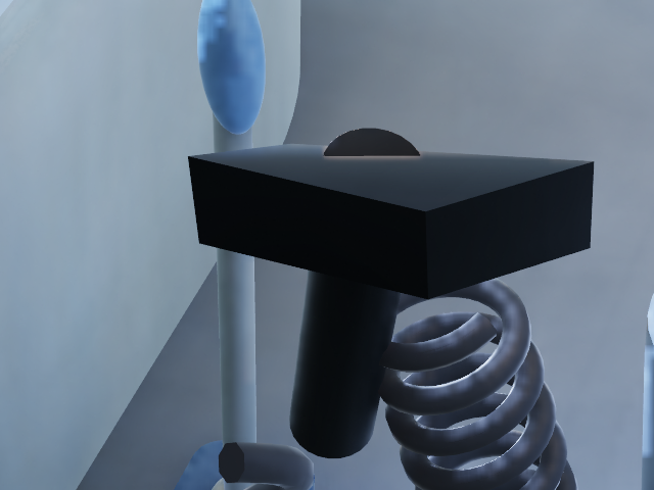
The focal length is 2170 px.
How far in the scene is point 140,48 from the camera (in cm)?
103.5

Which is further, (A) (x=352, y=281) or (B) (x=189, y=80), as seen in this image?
(B) (x=189, y=80)

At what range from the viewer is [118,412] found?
3.758 ft

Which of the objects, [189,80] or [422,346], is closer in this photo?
[422,346]

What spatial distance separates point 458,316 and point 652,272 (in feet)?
1.550

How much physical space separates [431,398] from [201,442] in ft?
1.416

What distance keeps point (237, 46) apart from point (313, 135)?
491 mm

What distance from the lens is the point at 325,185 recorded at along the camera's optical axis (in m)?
0.632

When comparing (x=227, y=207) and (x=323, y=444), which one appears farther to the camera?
(x=323, y=444)

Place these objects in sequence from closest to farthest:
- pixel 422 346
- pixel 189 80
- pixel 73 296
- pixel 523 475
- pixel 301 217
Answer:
pixel 301 217, pixel 422 346, pixel 523 475, pixel 73 296, pixel 189 80

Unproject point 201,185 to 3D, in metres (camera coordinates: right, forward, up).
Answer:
(-0.037, 0.649, 0.018)

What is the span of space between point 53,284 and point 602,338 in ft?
1.062

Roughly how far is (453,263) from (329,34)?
757 millimetres

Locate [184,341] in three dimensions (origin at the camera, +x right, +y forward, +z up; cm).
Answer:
(-7.8, 119.0, -5.3)

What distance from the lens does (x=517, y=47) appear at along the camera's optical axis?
1.366 metres

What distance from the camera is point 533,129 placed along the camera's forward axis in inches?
51.47

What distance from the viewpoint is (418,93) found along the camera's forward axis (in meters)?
1.337

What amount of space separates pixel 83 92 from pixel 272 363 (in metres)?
0.250

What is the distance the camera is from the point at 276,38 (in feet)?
4.072

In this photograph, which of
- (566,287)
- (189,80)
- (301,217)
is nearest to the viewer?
(301,217)

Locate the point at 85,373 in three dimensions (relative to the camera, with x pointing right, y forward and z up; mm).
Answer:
(-121, 1086, -64)

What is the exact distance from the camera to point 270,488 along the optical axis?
0.855m

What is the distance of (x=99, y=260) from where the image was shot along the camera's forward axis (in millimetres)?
1064
